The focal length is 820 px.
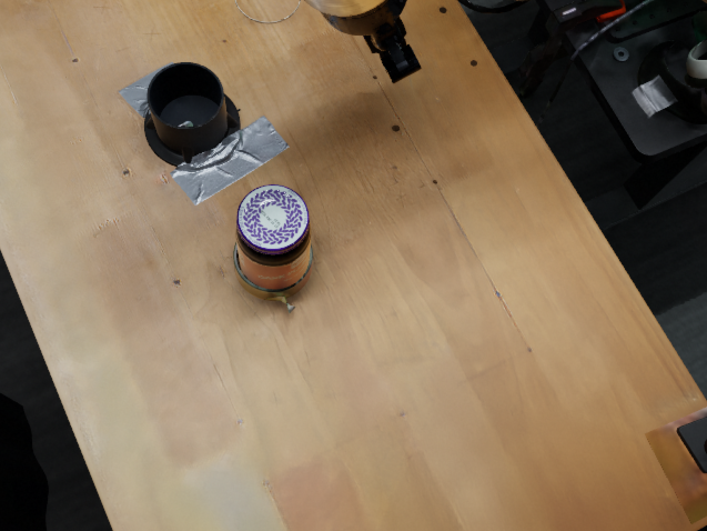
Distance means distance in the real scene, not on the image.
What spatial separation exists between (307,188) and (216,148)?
4.28 inches

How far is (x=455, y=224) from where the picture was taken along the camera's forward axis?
0.902 metres

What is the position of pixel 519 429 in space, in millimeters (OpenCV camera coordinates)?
(169, 166, 832)

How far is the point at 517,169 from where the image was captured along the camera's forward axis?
93.1 cm

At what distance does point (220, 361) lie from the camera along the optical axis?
0.829 meters

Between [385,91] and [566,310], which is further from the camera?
[385,91]

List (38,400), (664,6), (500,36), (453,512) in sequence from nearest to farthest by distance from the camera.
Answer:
1. (453,512)
2. (664,6)
3. (38,400)
4. (500,36)

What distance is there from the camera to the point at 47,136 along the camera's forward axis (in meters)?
0.896

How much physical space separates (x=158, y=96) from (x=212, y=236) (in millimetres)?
163

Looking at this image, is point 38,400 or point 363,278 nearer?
point 363,278

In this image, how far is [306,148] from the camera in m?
0.918

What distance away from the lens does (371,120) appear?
3.072 ft

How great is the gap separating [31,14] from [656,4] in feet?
2.478

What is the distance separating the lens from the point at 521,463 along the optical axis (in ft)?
2.692

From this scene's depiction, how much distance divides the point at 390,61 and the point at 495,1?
149.8 cm

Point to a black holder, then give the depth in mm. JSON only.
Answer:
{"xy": [165, 96], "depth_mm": 900}

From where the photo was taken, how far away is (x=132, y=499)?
0.778 metres

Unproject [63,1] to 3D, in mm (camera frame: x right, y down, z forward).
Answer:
(-337, -306, 954)
